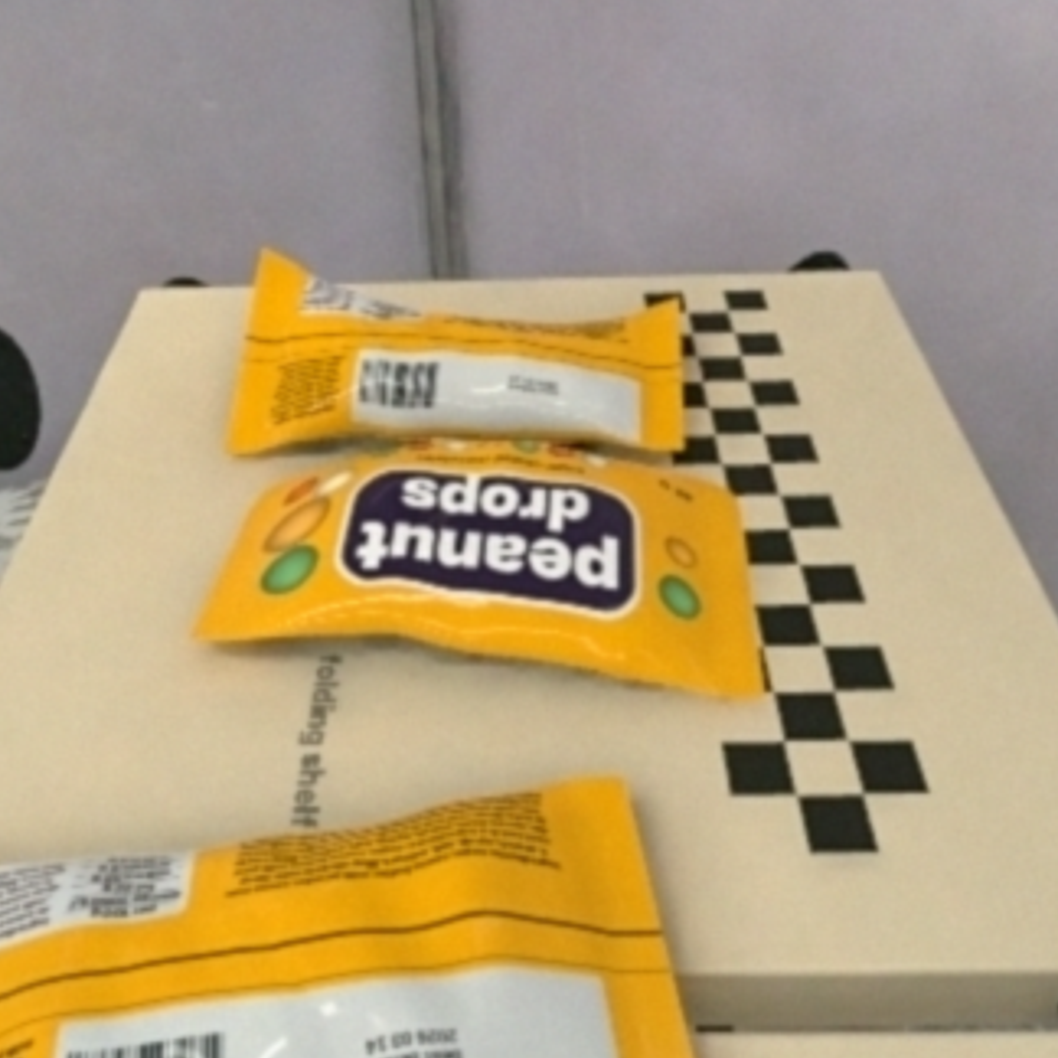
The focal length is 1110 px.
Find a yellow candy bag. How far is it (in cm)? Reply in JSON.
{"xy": [664, 618], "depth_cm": 24.1}
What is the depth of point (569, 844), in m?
0.195
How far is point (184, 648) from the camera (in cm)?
25.0
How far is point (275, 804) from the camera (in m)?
0.218
